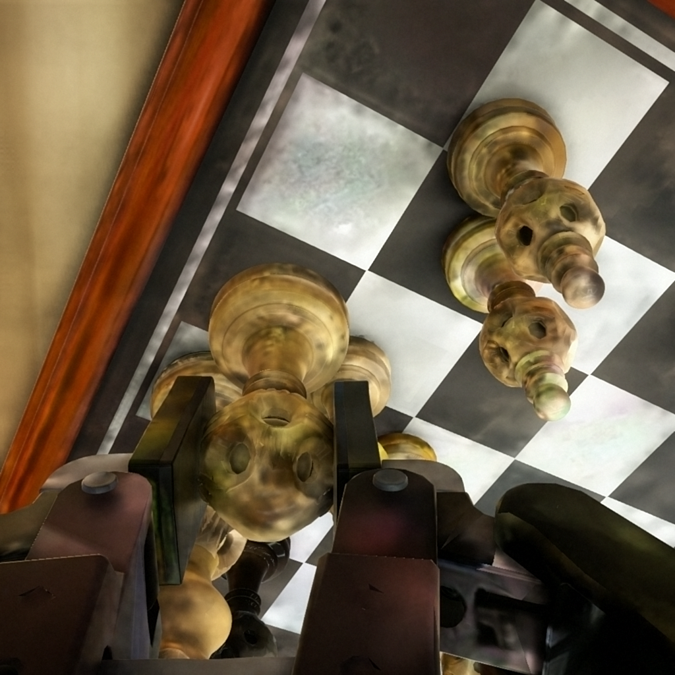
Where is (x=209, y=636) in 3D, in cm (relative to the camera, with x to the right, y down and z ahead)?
(-2.7, 6.3, 15.7)

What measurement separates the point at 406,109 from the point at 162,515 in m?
0.119

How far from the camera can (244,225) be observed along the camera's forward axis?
0.198 meters

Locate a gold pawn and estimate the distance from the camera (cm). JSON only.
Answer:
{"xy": [514, 332], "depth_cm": 16.1}

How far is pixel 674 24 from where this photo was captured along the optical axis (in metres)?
0.172

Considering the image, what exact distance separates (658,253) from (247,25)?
125 millimetres

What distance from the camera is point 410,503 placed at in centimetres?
9.2

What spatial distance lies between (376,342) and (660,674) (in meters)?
0.143

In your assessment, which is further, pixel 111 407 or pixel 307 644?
pixel 111 407

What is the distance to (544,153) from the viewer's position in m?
0.176

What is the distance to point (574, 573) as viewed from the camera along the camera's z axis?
0.262 feet

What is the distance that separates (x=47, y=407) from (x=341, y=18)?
0.149 m

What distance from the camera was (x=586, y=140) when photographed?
18.7 cm

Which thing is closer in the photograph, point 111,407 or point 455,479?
point 455,479

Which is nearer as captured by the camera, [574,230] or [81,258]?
[574,230]

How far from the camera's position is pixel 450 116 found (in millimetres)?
183

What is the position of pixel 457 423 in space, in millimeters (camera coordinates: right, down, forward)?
(39, 28, 239)

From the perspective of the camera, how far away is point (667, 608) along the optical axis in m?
0.073
